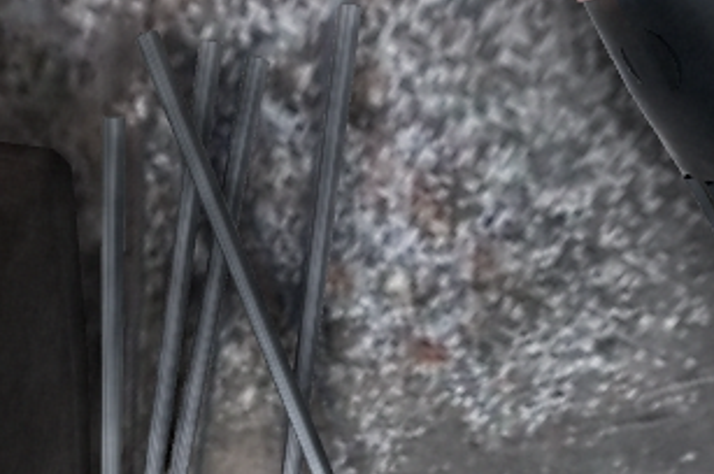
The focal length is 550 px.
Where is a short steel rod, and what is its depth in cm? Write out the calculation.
Location: (347, 22)
Edges: (300, 390), (350, 2)
Size in the image = √((350 − 300)² + (390 − 2)²) = 391 px
True size ≈ 10.2 cm
Distance = focal length × true size / size in the image = 550 × 10.2 / 391 = 14.3 cm
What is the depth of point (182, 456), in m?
0.160
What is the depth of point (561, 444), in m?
0.168
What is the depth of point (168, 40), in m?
0.143
